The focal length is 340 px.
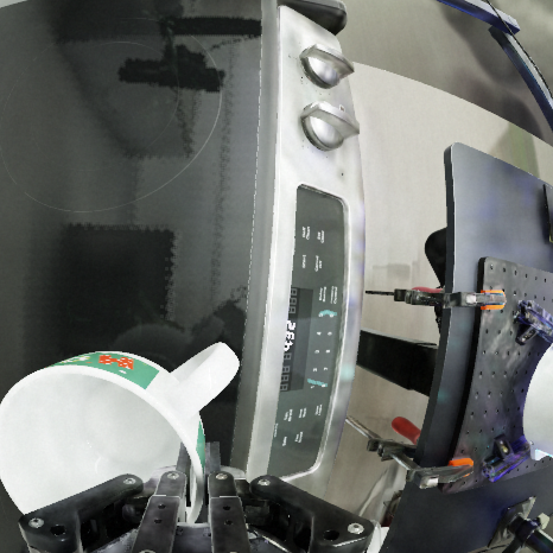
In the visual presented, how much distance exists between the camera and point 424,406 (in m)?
1.338

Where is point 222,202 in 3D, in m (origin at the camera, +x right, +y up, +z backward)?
(-0.044, 0.063, -0.278)

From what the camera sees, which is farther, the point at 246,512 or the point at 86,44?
the point at 86,44

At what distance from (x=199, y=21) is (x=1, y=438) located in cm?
40.2

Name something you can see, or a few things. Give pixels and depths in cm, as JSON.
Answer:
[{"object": "stove knob", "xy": [319, 126], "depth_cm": 29.5}]

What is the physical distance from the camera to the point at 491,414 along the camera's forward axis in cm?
36.0

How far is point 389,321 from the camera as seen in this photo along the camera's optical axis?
51.63 inches

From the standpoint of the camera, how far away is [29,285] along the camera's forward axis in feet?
0.790

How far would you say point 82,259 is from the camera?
0.827 ft

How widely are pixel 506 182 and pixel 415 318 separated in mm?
1023

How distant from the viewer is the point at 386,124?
1356 mm

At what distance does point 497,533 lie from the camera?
37.5 cm

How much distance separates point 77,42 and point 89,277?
0.262 metres

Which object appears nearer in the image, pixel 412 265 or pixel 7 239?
pixel 7 239

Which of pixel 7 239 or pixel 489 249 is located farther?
pixel 489 249

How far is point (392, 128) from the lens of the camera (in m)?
1.360

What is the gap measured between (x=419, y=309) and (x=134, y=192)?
4.316 ft

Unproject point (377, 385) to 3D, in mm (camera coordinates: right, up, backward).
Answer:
(426, -429, -1294)
